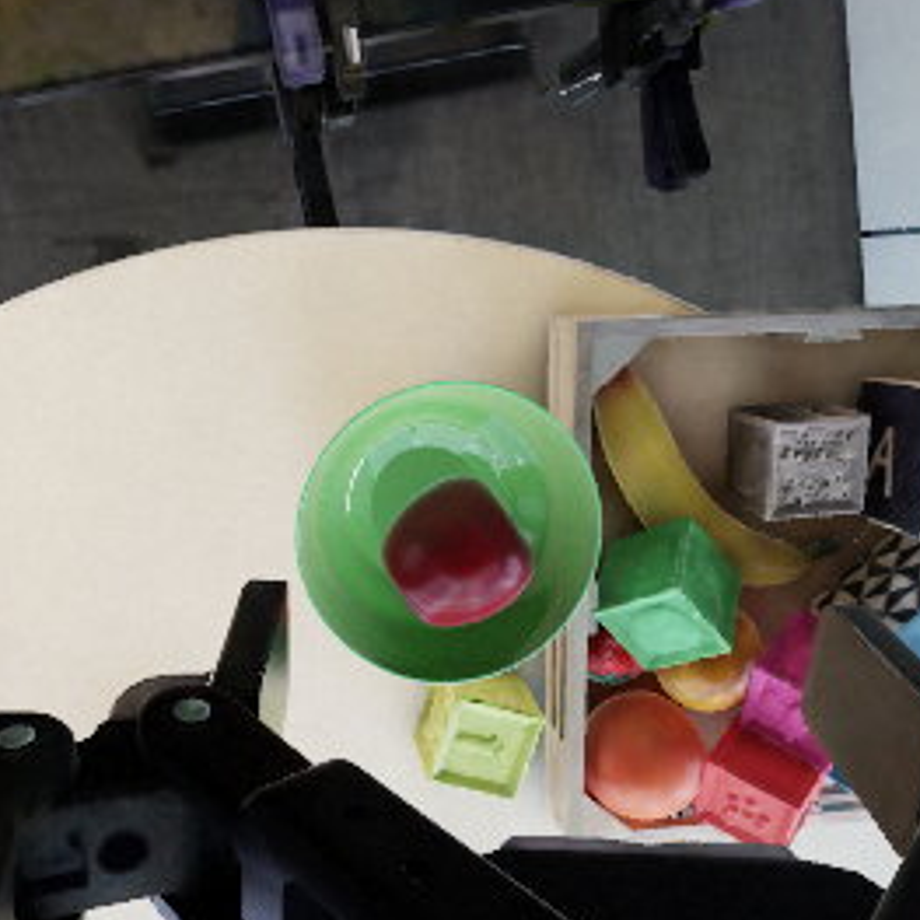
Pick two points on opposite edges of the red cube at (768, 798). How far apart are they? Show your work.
Real span ≈ 6.5 cm
Edge pixels: (706, 762), (804, 820)
Apparent span = sqrt((804 - 706)^2 + (820 - 762)^2) = 114 px
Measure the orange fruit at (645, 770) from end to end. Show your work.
Real span ≈ 6.9 cm
Edge pixels: (645, 692), (645, 817)
Apparent span = 817 - 692 = 125 px
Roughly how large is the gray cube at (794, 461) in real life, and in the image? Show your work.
Real span ≈ 7.3 cm
Edge pixels: (727, 461), (866, 461)
Apparent span = 866 - 727 = 139 px
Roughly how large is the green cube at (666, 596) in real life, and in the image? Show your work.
Real span ≈ 7.4 cm
Edge pixels: (649, 528), (682, 660)
Apparent span = sqrt((682 - 649)^2 + (660 - 528)^2) = 136 px
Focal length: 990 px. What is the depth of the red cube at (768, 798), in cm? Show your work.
Distance = focal length * real span / apparent span = 990 * 6.5 / 114 = 56.4 cm
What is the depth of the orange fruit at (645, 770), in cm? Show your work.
Distance = focal length * real span / apparent span = 990 * 6.9 / 125 = 54.6 cm
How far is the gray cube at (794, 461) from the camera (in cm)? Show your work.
Distance = focal length * real span / apparent span = 990 * 7.3 / 139 = 52.0 cm
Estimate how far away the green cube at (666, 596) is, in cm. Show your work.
Distance = focal length * real span / apparent span = 990 * 7.4 / 136 = 53.9 cm
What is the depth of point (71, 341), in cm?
51.8
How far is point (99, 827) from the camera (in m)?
0.108
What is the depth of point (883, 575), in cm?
56.8
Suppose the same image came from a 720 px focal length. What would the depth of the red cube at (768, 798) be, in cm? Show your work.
Distance = focal length * real span / apparent span = 720 * 6.5 / 114 = 41.1 cm
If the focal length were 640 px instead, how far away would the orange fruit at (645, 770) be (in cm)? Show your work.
Distance = focal length * real span / apparent span = 640 * 6.9 / 125 = 35.3 cm
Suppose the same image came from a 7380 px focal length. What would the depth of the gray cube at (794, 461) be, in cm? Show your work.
Distance = focal length * real span / apparent span = 7380 * 7.3 / 139 = 387.6 cm
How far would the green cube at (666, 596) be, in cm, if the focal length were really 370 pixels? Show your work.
Distance = focal length * real span / apparent span = 370 * 7.4 / 136 = 20.1 cm
